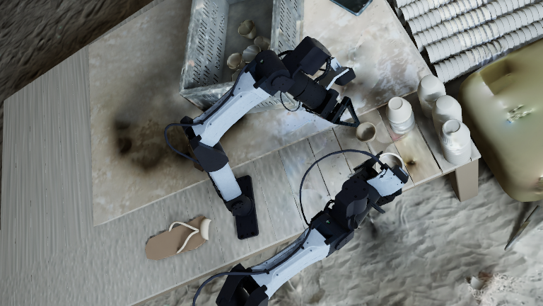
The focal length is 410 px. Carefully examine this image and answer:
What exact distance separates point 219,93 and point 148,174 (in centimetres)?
45.2

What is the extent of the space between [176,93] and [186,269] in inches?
26.29

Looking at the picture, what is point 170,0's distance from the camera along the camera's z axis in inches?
71.37

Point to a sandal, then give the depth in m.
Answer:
(168, 241), 1.400 m

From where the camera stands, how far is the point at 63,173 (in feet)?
5.76

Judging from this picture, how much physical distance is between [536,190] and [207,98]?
3.461 ft

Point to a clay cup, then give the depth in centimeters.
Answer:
(404, 111), 108.5 centimeters

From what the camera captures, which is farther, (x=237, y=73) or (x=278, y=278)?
(x=237, y=73)

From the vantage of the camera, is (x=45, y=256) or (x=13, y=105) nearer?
(x=45, y=256)

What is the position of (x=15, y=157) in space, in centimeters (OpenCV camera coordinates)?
(-120.0, 2.2, 194.2)

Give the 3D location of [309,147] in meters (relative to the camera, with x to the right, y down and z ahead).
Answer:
(0.119, -0.017, 1.300)

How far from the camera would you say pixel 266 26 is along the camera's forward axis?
59.76 inches

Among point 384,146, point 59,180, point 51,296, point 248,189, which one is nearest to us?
point 384,146

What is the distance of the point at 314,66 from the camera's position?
0.89 meters

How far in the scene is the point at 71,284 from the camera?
153.4cm

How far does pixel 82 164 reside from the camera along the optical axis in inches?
67.94

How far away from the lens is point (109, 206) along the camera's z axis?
156.3 centimetres

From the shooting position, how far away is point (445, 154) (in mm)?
1069

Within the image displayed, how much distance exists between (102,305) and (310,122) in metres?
0.95
